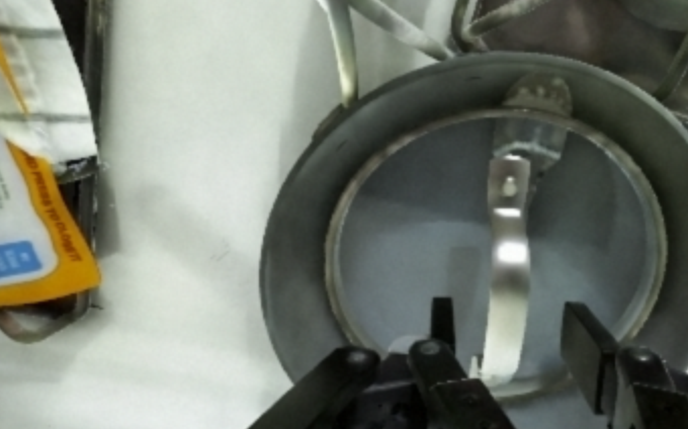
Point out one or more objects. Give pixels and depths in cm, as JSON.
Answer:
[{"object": "spoon", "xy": [545, 96], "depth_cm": 17.0}]

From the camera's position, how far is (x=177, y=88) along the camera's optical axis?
26.4cm

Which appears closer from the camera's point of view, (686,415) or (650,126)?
(686,415)

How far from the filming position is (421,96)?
7.15 inches

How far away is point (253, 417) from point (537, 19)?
0.317 meters

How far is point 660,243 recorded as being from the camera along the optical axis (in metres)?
0.180

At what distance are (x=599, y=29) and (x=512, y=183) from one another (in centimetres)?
13.8

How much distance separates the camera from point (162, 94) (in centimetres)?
26.6

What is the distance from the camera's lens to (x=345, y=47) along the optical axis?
15.7 centimetres

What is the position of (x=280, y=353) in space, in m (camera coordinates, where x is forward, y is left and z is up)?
(0.210, 0.024, -0.062)

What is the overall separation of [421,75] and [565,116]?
0.213 feet

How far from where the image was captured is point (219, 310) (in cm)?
30.8

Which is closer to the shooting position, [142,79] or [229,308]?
[142,79]

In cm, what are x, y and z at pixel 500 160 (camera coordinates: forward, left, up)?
(17.5, -6.7, 2.2)

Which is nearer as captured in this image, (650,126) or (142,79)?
(650,126)

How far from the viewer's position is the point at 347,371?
10.7 cm

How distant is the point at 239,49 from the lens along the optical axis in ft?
0.823

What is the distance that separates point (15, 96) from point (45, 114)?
1.2cm
